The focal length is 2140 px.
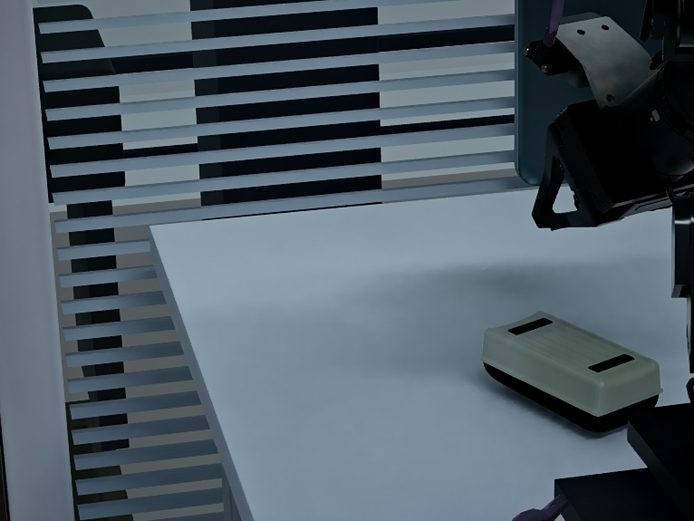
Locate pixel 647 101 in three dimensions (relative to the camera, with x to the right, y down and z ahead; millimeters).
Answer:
(171, -90, 1219)

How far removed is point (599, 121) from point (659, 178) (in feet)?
0.16

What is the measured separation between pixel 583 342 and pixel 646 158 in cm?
15.0

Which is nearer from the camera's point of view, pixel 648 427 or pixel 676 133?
pixel 648 427

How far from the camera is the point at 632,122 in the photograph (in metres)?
1.23

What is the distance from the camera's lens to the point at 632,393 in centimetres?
129.4

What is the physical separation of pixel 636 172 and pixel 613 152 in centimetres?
1.8

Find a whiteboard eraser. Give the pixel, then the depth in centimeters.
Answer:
[577, 384], 129.2 centimeters

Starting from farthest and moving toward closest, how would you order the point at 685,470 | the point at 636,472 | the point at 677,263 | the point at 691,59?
the point at 691,59 → the point at 636,472 → the point at 685,470 → the point at 677,263

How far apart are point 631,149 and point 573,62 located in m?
0.08

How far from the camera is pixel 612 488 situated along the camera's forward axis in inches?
36.23

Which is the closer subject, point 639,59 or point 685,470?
point 685,470

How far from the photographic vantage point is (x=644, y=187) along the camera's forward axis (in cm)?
124.3

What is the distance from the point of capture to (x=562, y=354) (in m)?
1.31

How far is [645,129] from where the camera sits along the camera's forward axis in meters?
1.22

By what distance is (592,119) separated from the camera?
1244mm

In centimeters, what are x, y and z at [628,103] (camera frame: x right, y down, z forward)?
(16.3, -9.1, 123.9)

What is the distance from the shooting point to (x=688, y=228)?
805mm
